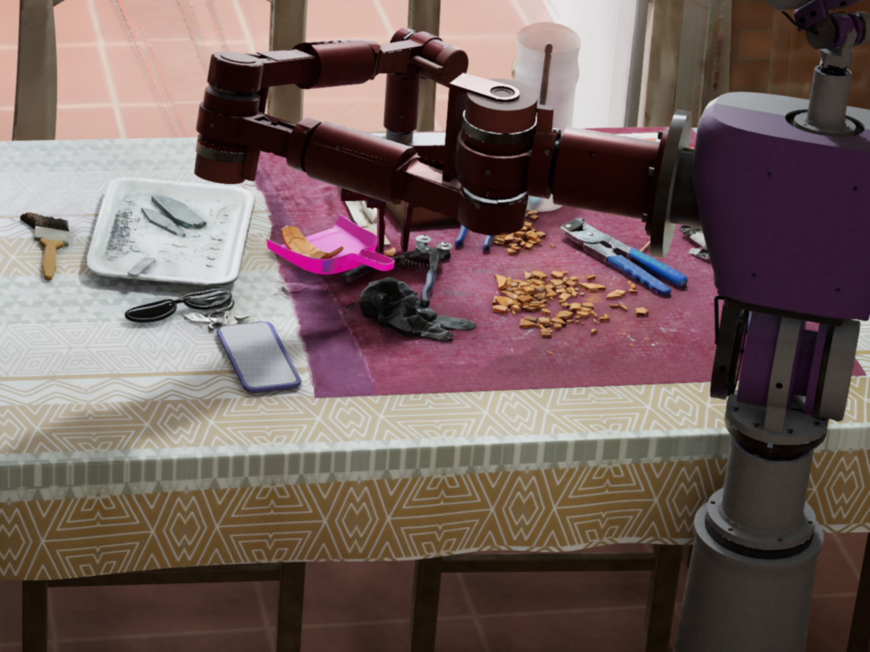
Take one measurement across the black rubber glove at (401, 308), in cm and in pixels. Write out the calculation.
Physical size ≈ 14.0 cm
Edges: (364, 288), (453, 337)
Apparent size = √((453 - 364)² + (337 - 288)²) = 102 px
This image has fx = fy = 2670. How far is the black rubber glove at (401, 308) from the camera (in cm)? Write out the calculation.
Depth = focal length · physical size / apparent size = 2670 · 14.0 / 102 = 366.5 cm
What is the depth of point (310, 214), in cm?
385.5
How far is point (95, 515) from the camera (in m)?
3.268
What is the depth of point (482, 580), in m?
4.431
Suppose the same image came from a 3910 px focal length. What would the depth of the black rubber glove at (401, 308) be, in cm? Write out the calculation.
Depth = focal length · physical size / apparent size = 3910 · 14.0 / 102 = 536.7 cm
